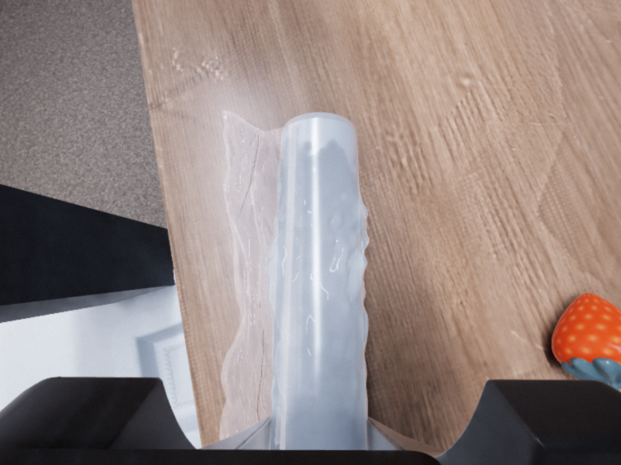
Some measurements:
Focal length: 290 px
<question>Between the red toy fruit at (618, 361) and the surface at (72, 103), what's the distance? Tell me briefly.</question>
<answer>The distance is about 66.7 inches.</answer>
<question>Let me know the depth of the surface at (337, 6). Tell me briefly.</question>
<answer>Depth: 8.6 inches.</answer>
<question>From the camera, how far is the red toy fruit at (618, 361)? Tell me briefly.</question>
<answer>It's 5.8 inches away.</answer>
<question>What's the spatial distance between the surface at (540, 419) and the surface at (337, 6)? Tell me briefly.</question>
<answer>Looks like 11.0 inches.</answer>
<question>Guess how far the surface at (471, 244) is from the lens. Tell me briefly.</question>
<answer>It's roughly 7.7 inches from the lens.</answer>
<question>Report the depth value at the surface at (396, 428). Tell me briefly.</question>
<answer>Close to 7.3 inches.</answer>
